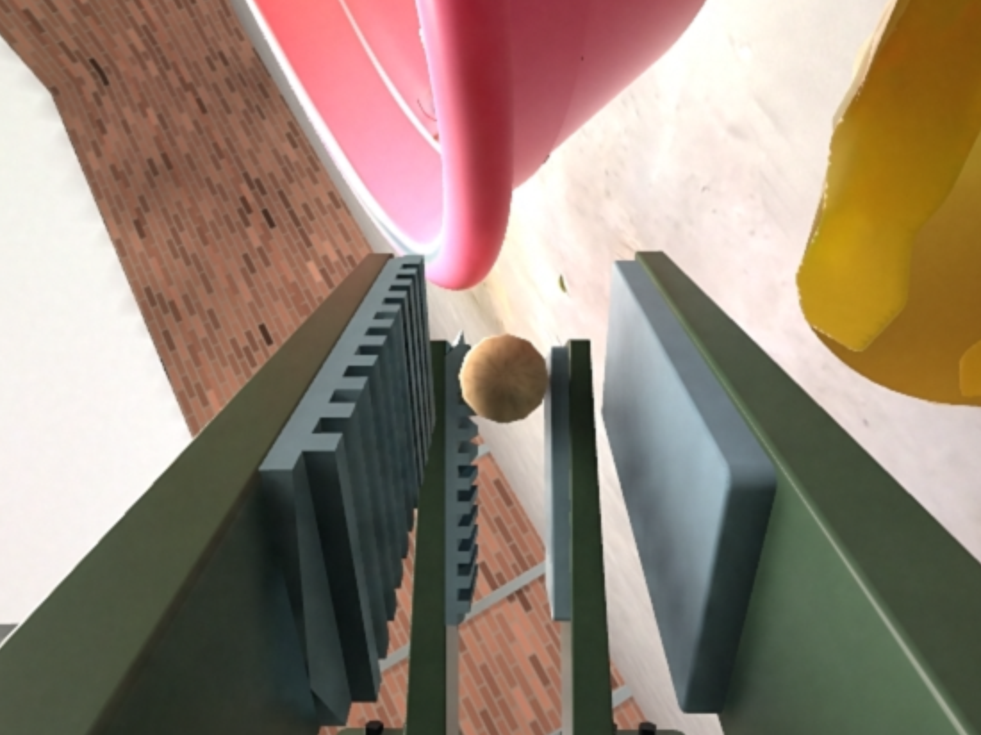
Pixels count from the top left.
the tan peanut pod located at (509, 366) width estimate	1.3cm.
